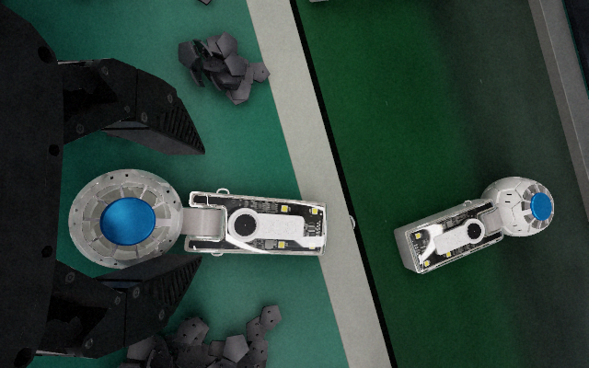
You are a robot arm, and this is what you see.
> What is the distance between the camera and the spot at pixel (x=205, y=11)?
About 0.242 meters
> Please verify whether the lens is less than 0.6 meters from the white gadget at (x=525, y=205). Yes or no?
Yes
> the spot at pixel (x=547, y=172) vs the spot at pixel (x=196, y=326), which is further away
The spot at pixel (x=547, y=172)
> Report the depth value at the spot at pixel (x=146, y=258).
About 0.174 meters
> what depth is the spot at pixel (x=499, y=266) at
About 0.333 meters
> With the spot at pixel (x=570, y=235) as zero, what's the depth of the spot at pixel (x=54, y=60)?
About -0.303 meters
